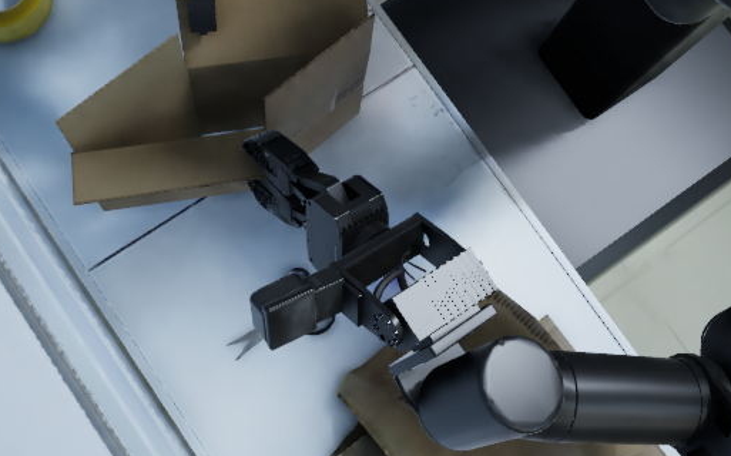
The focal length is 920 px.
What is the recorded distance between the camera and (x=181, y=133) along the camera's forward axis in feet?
3.45

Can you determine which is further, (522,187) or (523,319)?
(522,187)

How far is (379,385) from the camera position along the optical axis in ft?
3.48

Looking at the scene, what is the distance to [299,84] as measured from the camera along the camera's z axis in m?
0.89

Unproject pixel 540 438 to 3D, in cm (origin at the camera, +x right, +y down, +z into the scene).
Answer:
(13.9, 16.7, 73.4)

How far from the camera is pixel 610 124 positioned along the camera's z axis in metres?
1.50

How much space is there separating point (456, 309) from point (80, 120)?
398mm

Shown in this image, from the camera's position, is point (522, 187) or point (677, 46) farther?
point (522, 187)

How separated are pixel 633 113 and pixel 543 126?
0.508 ft

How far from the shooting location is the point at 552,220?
1.45m

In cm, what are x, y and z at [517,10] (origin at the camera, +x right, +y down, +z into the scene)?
(25.3, -36.0, 151.9)

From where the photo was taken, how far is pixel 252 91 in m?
1.01

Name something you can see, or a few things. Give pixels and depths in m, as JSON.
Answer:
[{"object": "brown cardboard box", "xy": [153, 126], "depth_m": 0.983}]

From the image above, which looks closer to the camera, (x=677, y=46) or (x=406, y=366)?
(x=406, y=366)

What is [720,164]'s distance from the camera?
1505 mm

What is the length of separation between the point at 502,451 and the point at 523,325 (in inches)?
5.64

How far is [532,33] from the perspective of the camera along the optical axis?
4.965 ft

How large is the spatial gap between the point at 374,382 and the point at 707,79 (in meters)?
0.85
